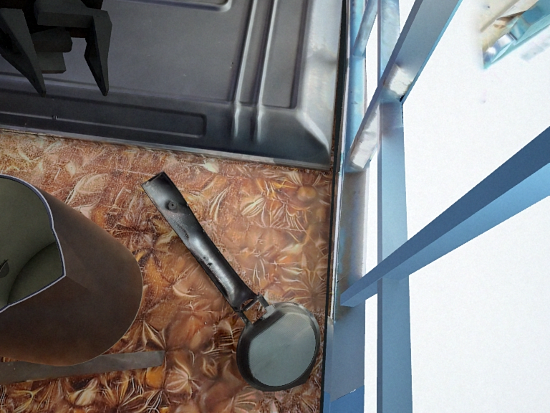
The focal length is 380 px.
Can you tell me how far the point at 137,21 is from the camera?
621 millimetres

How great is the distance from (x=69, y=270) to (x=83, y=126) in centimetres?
37.3

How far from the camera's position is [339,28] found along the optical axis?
675 millimetres

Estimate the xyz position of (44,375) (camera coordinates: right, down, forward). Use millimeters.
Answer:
(-281, 205, 462)

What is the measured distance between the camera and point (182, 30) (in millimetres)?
617

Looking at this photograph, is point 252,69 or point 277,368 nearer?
point 277,368

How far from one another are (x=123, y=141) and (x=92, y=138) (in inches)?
1.90

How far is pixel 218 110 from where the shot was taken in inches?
22.43

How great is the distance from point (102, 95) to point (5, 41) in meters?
0.18

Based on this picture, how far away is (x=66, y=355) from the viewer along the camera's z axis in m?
0.36

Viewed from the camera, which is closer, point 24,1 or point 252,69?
point 24,1

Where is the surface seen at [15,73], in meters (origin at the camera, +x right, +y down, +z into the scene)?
(-0.394, -0.202, 0.576)

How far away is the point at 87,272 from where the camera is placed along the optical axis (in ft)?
1.05

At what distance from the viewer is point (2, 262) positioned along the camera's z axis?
1.355 feet

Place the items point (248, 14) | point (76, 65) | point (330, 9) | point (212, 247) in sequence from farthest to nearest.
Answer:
point (330, 9), point (248, 14), point (76, 65), point (212, 247)

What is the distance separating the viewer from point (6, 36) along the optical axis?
389mm

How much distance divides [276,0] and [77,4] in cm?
34.1

